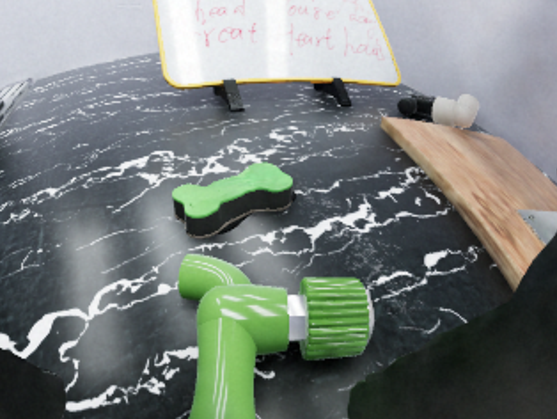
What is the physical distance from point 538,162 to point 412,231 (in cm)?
36.5

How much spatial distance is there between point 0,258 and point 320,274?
20.6 centimetres

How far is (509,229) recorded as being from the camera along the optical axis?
21.4 cm

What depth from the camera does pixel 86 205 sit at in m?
0.206

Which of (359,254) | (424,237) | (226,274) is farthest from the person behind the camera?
(424,237)

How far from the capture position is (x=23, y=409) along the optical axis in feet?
0.166

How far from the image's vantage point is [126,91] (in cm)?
42.4

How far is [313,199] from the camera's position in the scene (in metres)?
0.232

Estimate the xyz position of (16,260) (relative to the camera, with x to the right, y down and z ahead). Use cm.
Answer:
(-16.5, 2.6, 15.7)

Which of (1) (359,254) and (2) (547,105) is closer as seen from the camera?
(1) (359,254)

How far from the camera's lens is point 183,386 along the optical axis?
0.116 m

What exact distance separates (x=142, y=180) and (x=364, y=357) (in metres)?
0.197

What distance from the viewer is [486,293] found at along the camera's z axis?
17.8 cm

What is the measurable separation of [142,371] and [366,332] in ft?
0.313

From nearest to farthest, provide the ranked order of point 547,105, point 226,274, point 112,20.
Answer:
1. point 226,274
2. point 547,105
3. point 112,20

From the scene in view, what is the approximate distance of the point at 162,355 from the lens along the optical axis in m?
0.126

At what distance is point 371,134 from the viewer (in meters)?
0.347

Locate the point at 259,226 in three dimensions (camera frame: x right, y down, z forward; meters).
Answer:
(-0.012, 0.011, 0.203)

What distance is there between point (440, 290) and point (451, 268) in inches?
0.96

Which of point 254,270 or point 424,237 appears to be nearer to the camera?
point 254,270

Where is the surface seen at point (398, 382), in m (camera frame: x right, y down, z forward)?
(0.027, 0.036, 0.061)

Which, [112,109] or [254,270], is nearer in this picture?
[254,270]

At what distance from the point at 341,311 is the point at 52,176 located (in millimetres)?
259
